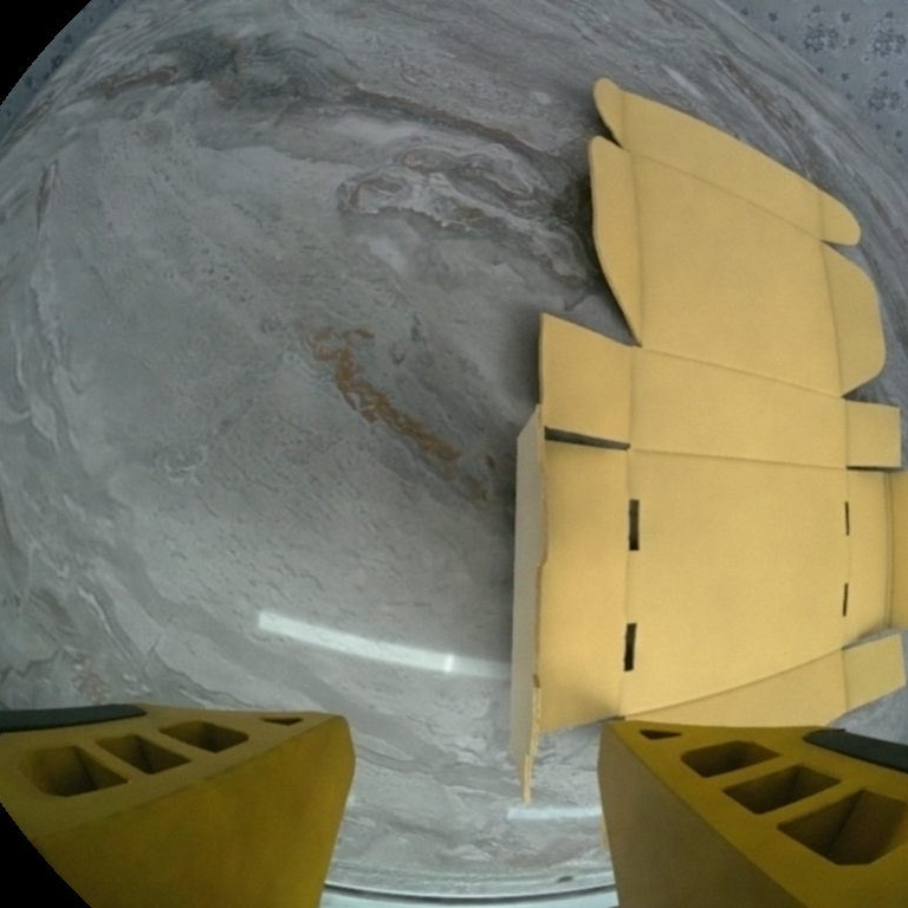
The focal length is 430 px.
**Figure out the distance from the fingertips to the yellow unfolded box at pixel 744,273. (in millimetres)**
About 213 millimetres.

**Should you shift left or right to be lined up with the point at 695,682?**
Right.

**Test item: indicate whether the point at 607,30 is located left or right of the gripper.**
Right.

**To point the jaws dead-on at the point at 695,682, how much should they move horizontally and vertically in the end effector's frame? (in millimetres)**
Right: 81 millimetres and down: 41 millimetres.

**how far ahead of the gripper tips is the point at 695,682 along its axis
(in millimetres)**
About 78 millimetres.

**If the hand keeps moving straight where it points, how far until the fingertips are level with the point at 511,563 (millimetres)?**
About 79 millimetres.

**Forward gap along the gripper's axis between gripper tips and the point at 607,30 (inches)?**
About 4.4 inches.

